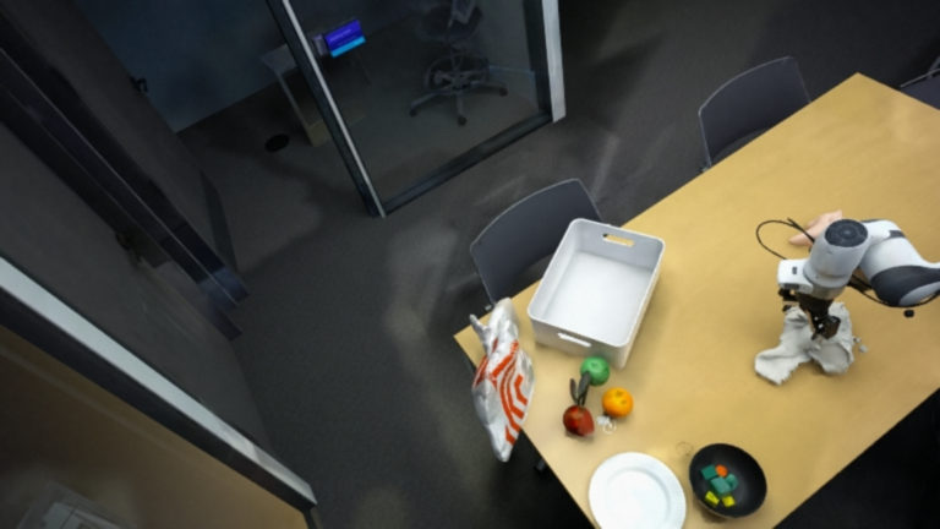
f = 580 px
farther object (the red produce | the white storage box): the white storage box
the white storage box width: 0.30 m
the chair at pixel [770, 93] compared to the black bowl, nearer: the black bowl
